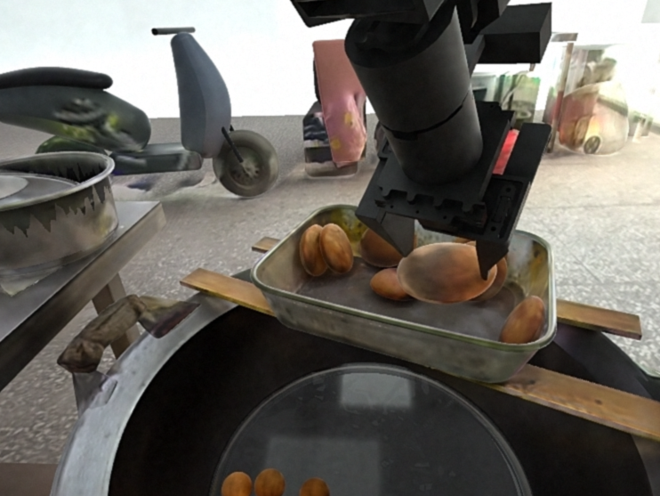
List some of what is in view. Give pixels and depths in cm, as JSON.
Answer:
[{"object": "fried ball", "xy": [241, 490], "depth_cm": 50.1}, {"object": "wooden slat", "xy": [617, 328], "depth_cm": 49.4}, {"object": "metal pot", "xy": [85, 230], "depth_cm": 49.0}]

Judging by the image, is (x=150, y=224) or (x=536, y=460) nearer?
(x=536, y=460)

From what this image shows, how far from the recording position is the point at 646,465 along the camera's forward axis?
0.380m

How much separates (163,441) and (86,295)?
198mm

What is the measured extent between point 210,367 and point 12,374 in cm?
24.8

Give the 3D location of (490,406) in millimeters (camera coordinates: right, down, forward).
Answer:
(239, 236, 599)

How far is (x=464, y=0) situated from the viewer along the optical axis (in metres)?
0.216

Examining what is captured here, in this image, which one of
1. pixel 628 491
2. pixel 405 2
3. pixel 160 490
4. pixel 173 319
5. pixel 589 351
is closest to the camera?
pixel 405 2

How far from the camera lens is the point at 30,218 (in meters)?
0.441

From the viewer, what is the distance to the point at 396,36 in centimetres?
19.8

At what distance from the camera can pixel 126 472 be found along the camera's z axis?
42.5 centimetres

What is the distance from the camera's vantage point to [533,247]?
54.9cm

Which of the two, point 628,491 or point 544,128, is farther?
point 628,491

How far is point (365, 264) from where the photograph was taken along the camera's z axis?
639mm

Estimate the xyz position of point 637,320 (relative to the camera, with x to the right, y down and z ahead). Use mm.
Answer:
(385, 91, 504)

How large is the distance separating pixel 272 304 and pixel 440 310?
0.219 m

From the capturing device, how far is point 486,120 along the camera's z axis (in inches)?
11.20

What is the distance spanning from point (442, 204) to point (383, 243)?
1.119 feet
